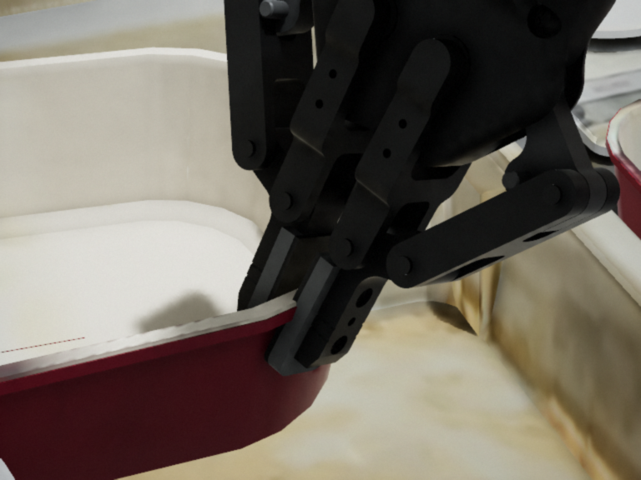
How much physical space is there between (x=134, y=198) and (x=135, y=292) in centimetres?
4.7

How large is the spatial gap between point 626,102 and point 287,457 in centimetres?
35.2

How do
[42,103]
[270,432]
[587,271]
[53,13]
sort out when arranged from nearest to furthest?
[270,432] → [42,103] → [587,271] → [53,13]

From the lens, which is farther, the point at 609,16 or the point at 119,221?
the point at 609,16

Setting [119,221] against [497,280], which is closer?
[119,221]

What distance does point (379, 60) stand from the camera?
0.462 m

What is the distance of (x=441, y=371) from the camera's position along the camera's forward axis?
32.16 inches

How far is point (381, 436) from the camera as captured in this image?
0.778m

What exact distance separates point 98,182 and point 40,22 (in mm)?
207

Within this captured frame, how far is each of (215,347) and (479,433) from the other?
319mm

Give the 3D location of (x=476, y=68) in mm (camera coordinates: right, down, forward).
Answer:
(39, -43, 445)

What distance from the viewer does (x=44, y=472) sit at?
0.494 m

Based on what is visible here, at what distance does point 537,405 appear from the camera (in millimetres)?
797

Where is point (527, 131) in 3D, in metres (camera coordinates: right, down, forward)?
(0.052, -0.027, 0.445)

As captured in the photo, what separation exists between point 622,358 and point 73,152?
254 millimetres

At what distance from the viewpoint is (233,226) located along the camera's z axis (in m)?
0.609

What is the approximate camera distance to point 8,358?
555mm

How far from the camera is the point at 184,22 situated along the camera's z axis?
0.830m

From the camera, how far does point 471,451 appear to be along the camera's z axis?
0.769 m

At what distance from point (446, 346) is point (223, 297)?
0.272m

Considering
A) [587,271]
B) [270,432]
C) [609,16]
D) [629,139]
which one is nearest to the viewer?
[270,432]

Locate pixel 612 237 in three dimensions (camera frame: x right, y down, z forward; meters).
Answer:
(0.124, -0.001, 0.751)

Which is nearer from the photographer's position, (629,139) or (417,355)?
(417,355)
